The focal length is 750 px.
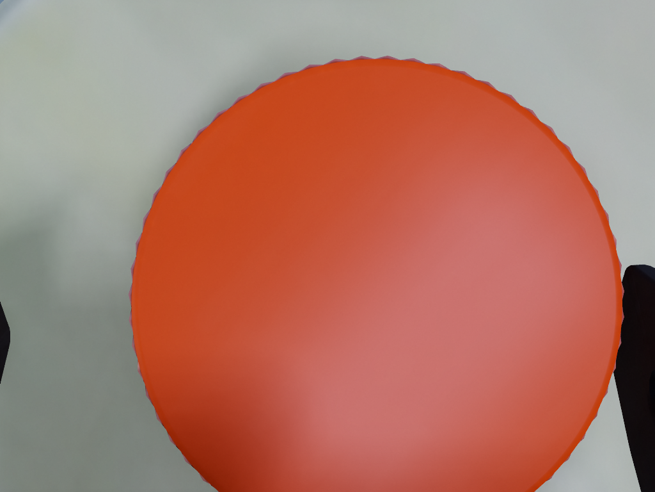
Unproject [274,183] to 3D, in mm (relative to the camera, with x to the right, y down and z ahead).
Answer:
(-5, -6, 76)

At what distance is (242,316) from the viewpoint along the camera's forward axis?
0.252 ft

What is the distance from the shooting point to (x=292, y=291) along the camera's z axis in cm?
7.7

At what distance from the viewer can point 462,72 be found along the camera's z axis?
0.08m

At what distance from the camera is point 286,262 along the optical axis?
3.02 inches

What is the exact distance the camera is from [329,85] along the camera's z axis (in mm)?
76

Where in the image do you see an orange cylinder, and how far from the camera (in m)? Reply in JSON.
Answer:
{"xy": [340, 234], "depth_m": 0.077}

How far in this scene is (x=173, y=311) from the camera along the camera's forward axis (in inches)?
3.03

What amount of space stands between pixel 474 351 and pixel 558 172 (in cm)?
2.0

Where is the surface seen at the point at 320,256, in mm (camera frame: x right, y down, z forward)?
(-1, 1, 77)

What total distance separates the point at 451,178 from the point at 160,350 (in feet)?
0.11

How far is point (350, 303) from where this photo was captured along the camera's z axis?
3.03 inches

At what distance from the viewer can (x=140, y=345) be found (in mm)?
77
